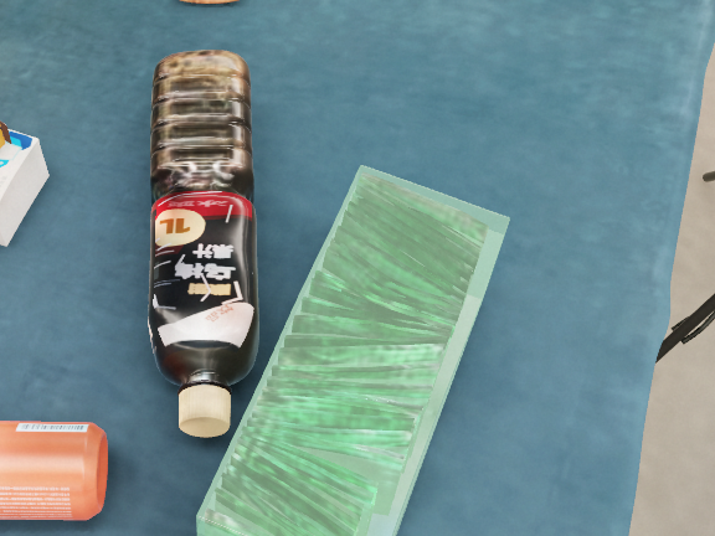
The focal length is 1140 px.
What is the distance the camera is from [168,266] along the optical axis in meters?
0.68

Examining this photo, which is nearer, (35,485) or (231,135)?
(35,485)

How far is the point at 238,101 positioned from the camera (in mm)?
756

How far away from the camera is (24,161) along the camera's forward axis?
29.26 inches

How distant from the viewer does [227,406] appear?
66.3 cm

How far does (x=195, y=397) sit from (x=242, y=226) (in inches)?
4.47

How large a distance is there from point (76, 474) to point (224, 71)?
292 millimetres

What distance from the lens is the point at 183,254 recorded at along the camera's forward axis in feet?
2.25

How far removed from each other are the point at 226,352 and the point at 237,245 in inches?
2.73

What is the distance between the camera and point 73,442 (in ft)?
2.06

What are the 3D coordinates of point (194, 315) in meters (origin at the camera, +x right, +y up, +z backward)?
(-0.095, -0.028, -0.665)

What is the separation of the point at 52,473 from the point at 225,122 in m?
0.26

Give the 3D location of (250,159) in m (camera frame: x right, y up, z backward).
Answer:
(-0.069, 0.070, -0.737)

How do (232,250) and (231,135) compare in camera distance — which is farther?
(231,135)

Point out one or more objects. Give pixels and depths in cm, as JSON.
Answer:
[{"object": "dark drink bottle", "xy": [204, 125], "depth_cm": 74.1}, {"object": "green box", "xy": [428, 285], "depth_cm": 65.5}, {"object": "white small box", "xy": [8, 186], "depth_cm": 73.1}]

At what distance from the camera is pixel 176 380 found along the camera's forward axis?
675mm

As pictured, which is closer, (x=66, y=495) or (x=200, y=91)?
(x=66, y=495)

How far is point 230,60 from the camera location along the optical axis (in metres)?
0.77
